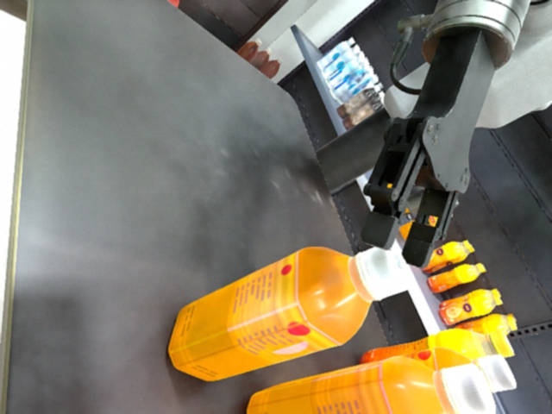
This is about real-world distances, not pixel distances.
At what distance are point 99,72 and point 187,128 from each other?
0.122 m

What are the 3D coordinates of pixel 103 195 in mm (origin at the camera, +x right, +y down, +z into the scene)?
(-163, -11, 308)

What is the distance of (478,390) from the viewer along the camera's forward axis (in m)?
0.217

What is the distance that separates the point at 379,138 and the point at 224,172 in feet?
1.645

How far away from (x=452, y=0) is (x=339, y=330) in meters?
0.230

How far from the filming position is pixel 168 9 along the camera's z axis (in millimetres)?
577

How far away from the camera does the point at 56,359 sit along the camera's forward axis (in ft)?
0.729

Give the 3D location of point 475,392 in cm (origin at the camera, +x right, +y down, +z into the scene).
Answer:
(13.4, 12.4, 21.8)

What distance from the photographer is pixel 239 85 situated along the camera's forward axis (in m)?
0.658

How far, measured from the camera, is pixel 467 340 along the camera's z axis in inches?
17.01

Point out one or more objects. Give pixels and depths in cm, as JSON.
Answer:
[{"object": "yellow capped juice bottle", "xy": [452, 313], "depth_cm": 118.6}, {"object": "brown bottle", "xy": [359, 99], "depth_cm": 153.1}]

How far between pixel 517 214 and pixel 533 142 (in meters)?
0.298

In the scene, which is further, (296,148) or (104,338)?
(296,148)

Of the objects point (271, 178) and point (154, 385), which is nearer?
point (154, 385)

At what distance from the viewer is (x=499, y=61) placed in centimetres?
22.2

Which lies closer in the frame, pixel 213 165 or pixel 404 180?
pixel 404 180

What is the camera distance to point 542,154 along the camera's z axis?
1.291 meters

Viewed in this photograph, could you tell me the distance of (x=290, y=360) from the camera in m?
0.400
